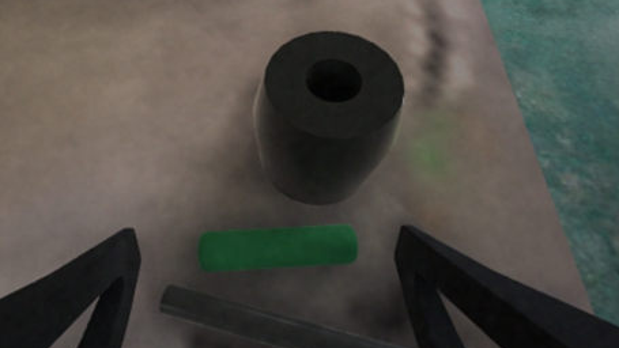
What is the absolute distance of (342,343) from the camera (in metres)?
0.115

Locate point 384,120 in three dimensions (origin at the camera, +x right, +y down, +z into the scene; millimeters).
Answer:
(21, -16, 110)

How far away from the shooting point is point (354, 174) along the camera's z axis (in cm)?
12.0

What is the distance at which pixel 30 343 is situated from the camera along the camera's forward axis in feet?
0.193

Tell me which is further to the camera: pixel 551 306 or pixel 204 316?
pixel 204 316

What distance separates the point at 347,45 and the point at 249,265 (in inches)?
3.20

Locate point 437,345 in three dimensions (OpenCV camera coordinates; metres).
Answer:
(0.032, 0.044, 0.100)

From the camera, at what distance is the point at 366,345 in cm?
11.6

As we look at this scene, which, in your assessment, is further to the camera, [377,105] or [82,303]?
[377,105]

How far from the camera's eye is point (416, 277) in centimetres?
10.9

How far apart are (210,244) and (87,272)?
4.5 centimetres

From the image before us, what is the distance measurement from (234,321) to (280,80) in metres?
0.078

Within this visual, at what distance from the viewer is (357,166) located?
0.383 feet

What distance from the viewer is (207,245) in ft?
0.388

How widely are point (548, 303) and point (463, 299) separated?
0.054 ft

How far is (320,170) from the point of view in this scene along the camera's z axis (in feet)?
0.380

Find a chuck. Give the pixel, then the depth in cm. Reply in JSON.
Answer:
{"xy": [350, 95], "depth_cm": 12.8}

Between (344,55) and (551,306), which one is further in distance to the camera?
(344,55)

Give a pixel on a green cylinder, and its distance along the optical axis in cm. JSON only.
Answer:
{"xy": [308, 249], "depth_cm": 12.3}
